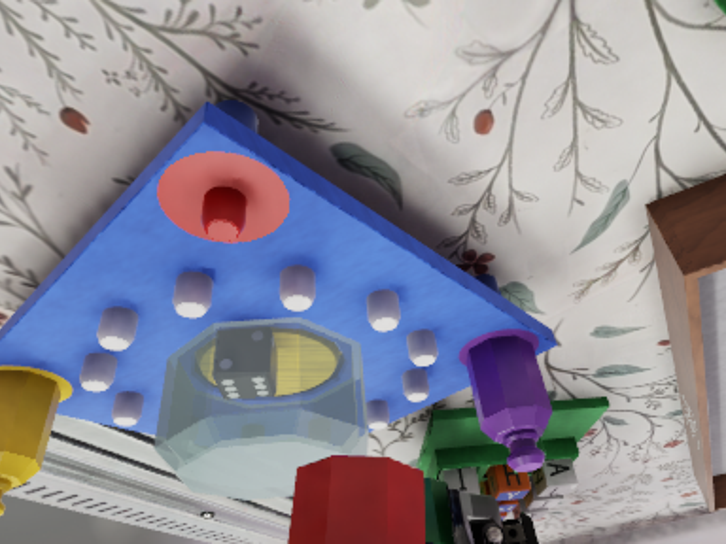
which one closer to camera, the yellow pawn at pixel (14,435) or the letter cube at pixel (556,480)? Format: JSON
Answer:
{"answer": "yellow pawn"}
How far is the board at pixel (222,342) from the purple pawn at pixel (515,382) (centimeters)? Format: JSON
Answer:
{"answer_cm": 8.9}
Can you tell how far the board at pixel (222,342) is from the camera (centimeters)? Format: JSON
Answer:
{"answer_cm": 15.6}
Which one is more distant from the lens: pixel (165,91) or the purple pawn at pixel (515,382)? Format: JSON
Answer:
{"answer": "purple pawn at pixel (515,382)"}
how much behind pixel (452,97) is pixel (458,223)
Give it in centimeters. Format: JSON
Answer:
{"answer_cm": 3.9}
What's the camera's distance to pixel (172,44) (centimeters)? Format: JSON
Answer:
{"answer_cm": 12.5}
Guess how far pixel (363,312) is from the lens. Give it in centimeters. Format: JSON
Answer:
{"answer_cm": 16.3}
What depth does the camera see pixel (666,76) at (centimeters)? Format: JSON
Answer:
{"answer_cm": 14.0}
